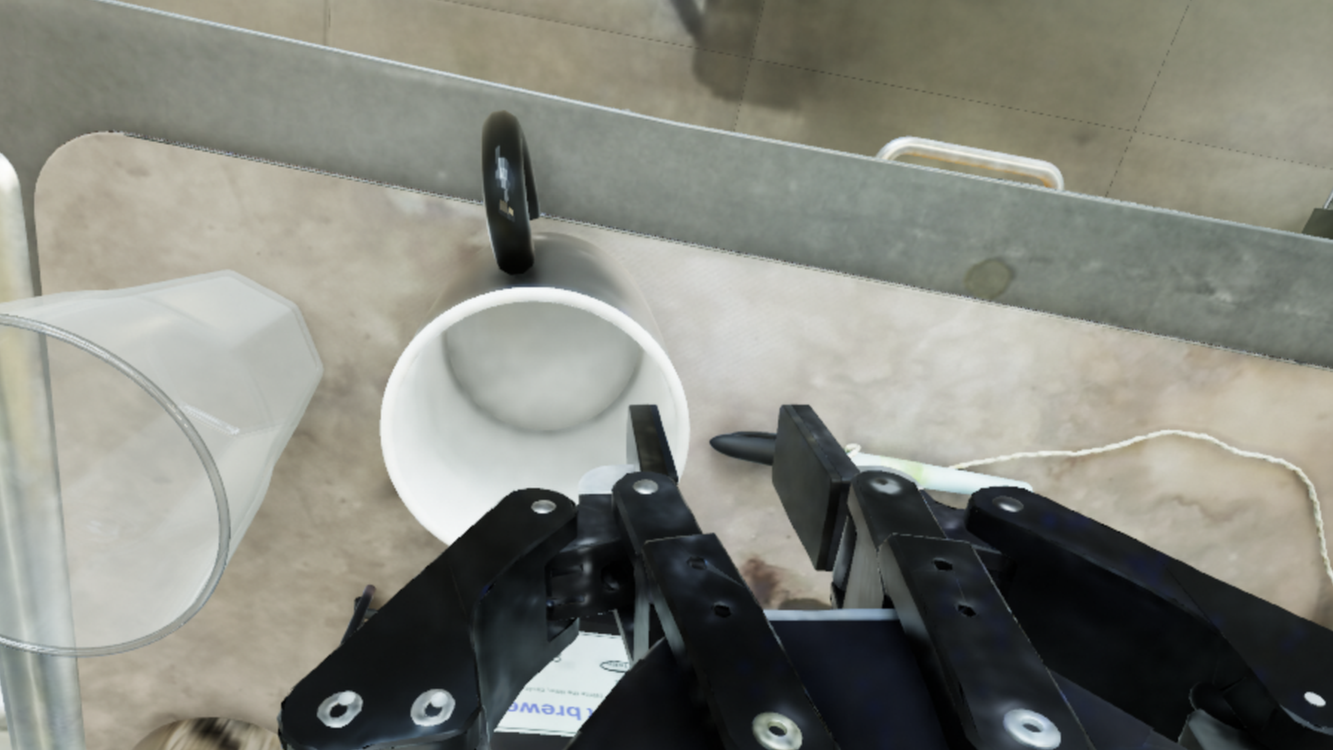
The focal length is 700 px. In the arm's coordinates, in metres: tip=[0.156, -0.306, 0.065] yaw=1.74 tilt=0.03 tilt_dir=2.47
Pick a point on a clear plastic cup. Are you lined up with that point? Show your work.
Clear plastic cup: pixel (40, 536)
Where the gripper would land: (655, 323)
Gap right in the image ≈ -0.194 m
Gap up in the image ≈ -0.041 m
Image right, in the arm's axes = (cos(yaw), sin(yaw)) = (cos(1.74), sin(1.74)) = (-0.168, 0.986)
Image up, in the arm's axes = (-sin(yaw), cos(yaw)) = (-0.986, -0.168)
Move = gap right · image right + gap up · image up = -0.194 · (-0.168, 0.986) + (-0.041) · (-0.986, -0.168) = (0.073, -0.184) m
Goal = tip + move = (0.156, -0.306) + (0.073, -0.184) = (0.229, -0.490) m
Distance to move = √(0.073² + (-0.184)²) = 0.198 m
Lined up (within 0.02 m)? 0.198 ≥ 0.02, so no
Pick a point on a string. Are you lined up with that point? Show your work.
String: pixel (1327, 566)
Where the gripper would land: (655, 323)
Gap right in the image ≈ 0.314 m
Gap up in the image ≈ -0.118 m
Image right, in the arm's axes = (cos(yaw), sin(yaw)) = (cos(1.74), sin(1.74)) = (-0.168, 0.986)
Image up, in the arm's axes = (-sin(yaw), cos(yaw)) = (-0.986, -0.168)
Move = gap right · image right + gap up · image up = 0.314 · (-0.168, 0.986) + (-0.118) · (-0.986, -0.168) = (0.064, 0.329) m
Goal = tip + move = (0.156, -0.306) + (0.064, 0.329) = (0.220, 0.023) m
Distance to move = √(0.064² + 0.329²) = 0.335 m
Lined up (within 0.02 m)? 0.335 ≥ 0.02, so no
